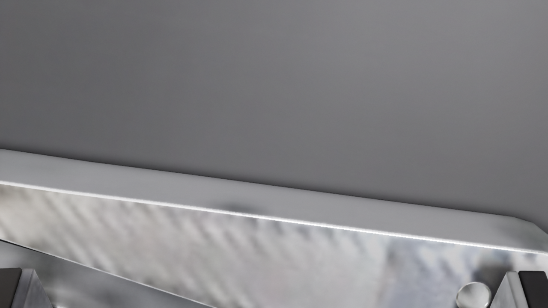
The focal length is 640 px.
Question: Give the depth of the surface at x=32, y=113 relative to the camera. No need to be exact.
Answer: 14 centimetres

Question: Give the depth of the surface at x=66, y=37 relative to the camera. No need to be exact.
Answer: 13 centimetres

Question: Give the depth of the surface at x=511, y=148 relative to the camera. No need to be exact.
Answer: 14 centimetres

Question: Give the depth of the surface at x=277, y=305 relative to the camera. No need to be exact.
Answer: 13 centimetres

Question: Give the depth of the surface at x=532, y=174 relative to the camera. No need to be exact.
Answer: 14 centimetres

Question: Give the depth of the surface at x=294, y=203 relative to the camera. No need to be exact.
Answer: 13 centimetres

